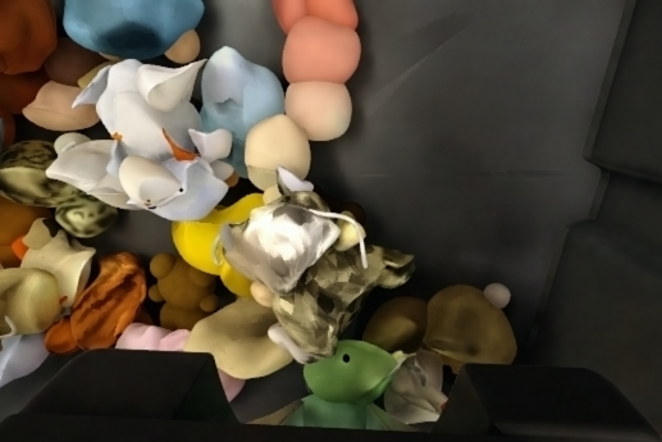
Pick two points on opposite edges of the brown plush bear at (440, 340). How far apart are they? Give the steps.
Real size ≈ 3.3 cm
Endpoints: (432, 297), (447, 373)
Apparent size = √((447 - 432)² + (373 - 297)²) = 77 px
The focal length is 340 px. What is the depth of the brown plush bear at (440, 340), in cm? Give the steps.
Distance from the camera = focal length × real size / apparent size = 340 × 3.3 / 77 = 14.6 cm
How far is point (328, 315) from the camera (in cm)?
11.1
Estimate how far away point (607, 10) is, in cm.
11.9
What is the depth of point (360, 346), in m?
0.130
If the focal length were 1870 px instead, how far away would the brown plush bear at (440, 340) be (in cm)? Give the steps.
Distance from the camera = focal length × real size / apparent size = 1870 × 3.3 / 77 = 80.1 cm
